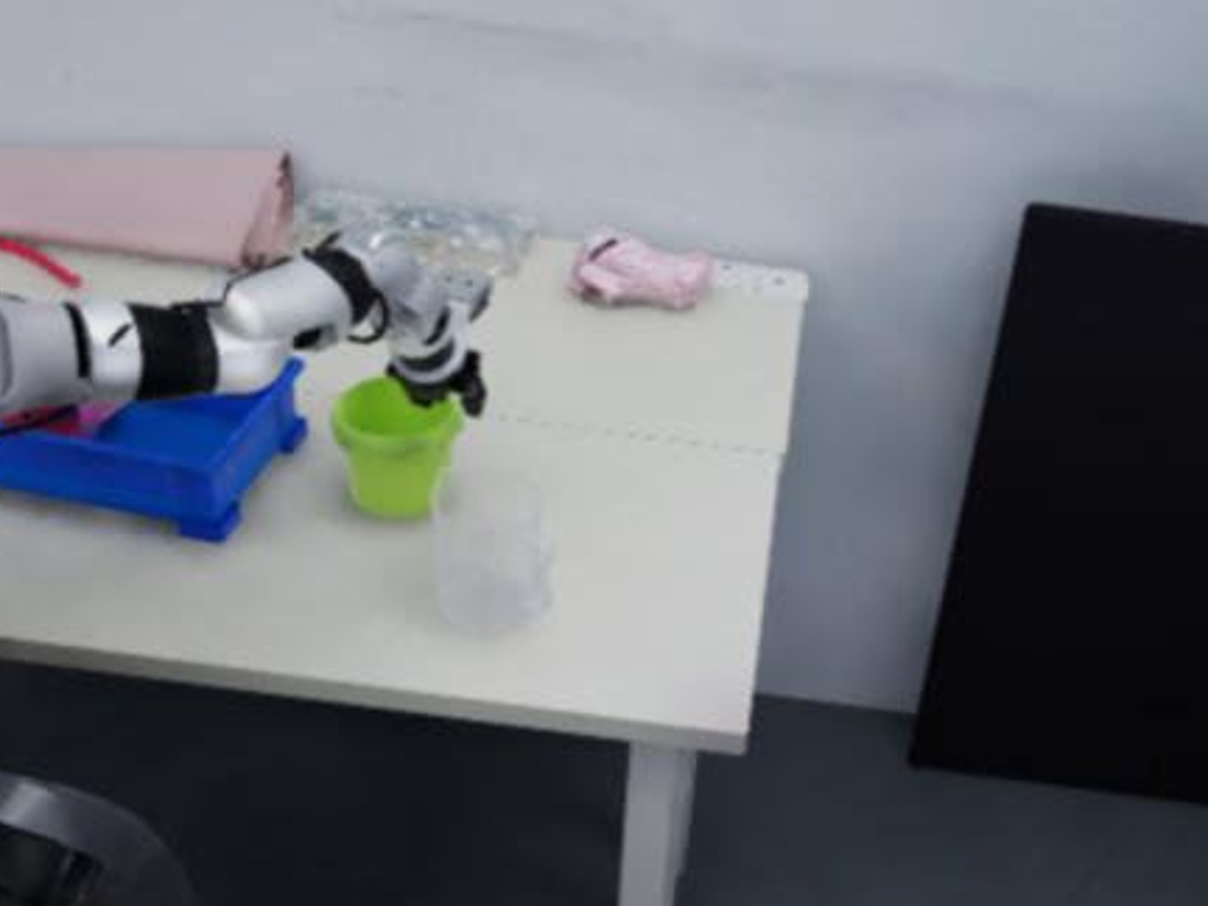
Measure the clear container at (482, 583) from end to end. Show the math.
Actual span ≈ 14.4 cm
Edges: (488, 464), (501, 631)
Apparent span = √((501 - 488)² + (631 - 464)²) = 168 px
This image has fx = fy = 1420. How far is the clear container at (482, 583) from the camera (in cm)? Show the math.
Depth = focal length × actual span / apparent span = 1420 × 14.4 / 168 = 121.7 cm
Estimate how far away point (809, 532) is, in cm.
207.3
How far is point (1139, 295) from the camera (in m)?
1.76
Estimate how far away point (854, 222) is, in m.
1.78
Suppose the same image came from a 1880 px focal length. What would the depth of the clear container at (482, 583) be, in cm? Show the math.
Depth = focal length × actual span / apparent span = 1880 × 14.4 / 168 = 161.1 cm
